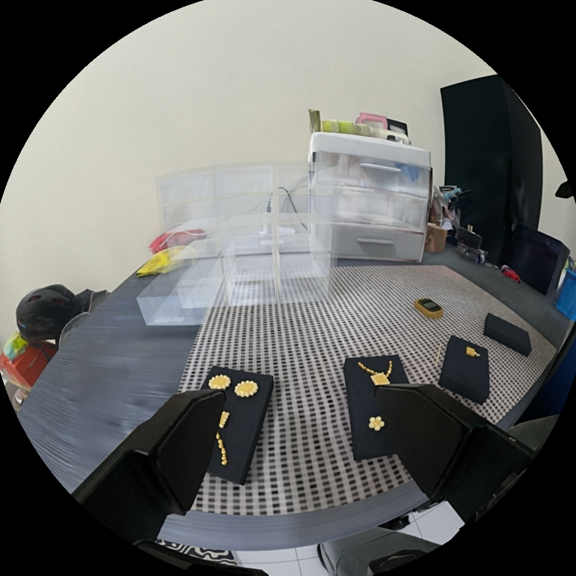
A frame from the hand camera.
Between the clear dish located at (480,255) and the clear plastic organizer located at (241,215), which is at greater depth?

clear dish

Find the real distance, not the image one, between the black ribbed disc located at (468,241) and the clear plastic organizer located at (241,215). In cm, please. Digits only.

58.4

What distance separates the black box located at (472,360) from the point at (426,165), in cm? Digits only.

35.5

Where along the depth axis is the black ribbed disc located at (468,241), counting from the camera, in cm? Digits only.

40.3

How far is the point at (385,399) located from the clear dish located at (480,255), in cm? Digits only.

59.8

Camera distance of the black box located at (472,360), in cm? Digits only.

12.1

